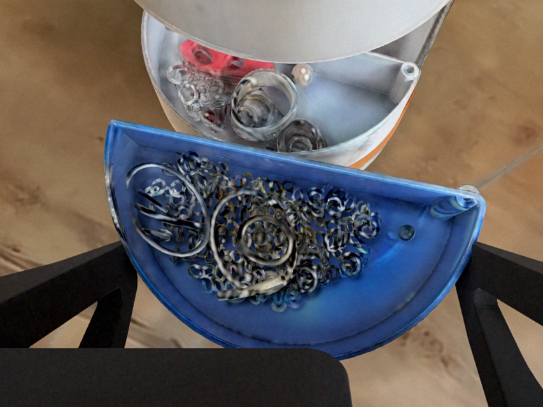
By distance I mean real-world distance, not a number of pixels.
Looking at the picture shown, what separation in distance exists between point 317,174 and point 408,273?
4.0 centimetres

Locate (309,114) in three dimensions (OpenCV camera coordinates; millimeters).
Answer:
(14, -33, 214)

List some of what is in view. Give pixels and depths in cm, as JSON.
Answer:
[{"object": "large pearl", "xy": [300, 76], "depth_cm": 21.0}, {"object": "silver round jewellery", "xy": [144, 210], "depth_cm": 16.1}]

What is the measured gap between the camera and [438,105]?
0.824 feet

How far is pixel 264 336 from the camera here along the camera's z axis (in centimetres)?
16.1

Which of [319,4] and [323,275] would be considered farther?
[323,275]

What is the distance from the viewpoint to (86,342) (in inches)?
5.28

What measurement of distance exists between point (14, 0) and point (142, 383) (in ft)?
0.83

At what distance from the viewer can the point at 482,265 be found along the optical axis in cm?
13.2

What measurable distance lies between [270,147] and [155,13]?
0.09 m

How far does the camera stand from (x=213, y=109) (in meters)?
0.21

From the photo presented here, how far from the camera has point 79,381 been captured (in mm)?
69

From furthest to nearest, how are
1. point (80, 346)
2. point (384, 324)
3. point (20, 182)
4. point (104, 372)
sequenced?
point (20, 182), point (384, 324), point (80, 346), point (104, 372)

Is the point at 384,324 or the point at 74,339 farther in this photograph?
the point at 74,339

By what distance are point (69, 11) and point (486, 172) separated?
202mm

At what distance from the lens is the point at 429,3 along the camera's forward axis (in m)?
0.12

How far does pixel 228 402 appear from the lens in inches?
2.55

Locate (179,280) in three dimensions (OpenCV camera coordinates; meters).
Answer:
(-0.026, 0.022, 0.164)
